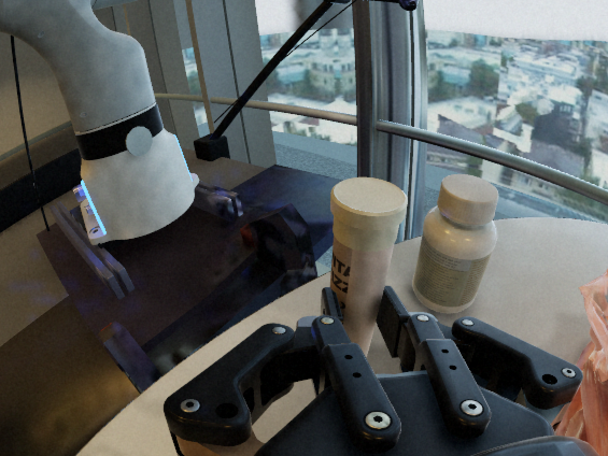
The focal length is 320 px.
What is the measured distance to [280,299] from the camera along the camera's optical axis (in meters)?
0.252

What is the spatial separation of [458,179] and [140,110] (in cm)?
32.5

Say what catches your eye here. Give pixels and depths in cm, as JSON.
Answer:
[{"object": "white bottle", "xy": [463, 266], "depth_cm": 19.5}]

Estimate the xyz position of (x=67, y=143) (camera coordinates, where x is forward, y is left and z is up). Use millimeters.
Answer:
(695, 640, 230)

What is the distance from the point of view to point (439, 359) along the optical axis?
3.43 inches

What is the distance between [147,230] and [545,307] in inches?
16.69

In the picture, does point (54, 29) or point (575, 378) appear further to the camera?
point (54, 29)

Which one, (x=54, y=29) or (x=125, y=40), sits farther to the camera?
(x=125, y=40)

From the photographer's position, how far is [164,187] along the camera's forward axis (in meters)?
0.367

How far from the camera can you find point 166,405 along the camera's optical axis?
2.79 inches

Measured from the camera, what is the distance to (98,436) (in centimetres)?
15.0

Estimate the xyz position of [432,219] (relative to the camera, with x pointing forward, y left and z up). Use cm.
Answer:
(20.7, -8.6, 0.5)

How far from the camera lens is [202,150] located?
689mm

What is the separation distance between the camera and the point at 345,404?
71 mm

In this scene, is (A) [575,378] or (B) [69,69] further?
(B) [69,69]

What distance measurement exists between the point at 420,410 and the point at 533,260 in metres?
0.270

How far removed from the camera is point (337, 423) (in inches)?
2.82

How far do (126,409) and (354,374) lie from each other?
0.581 feet
